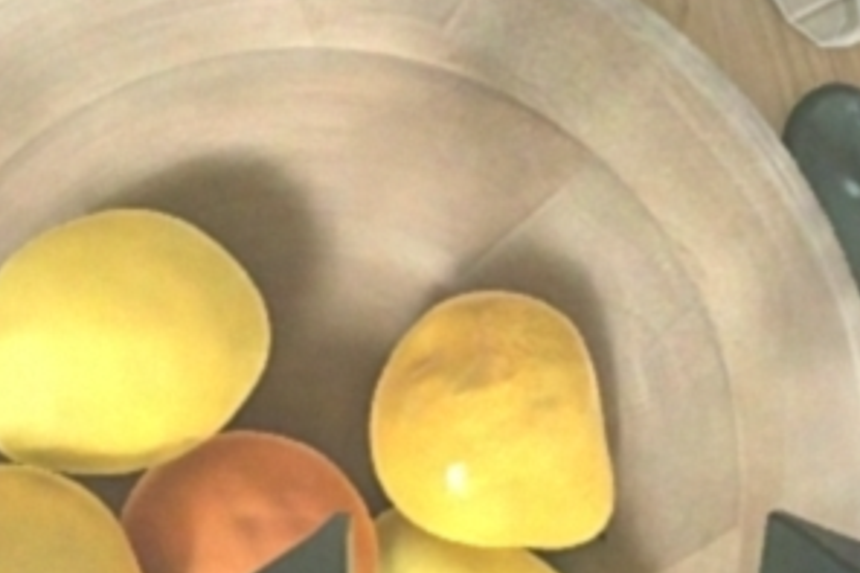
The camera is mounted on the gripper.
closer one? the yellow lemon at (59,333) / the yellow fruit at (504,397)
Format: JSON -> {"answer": "yellow lemon"}
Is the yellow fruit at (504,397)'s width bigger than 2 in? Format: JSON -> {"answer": true}
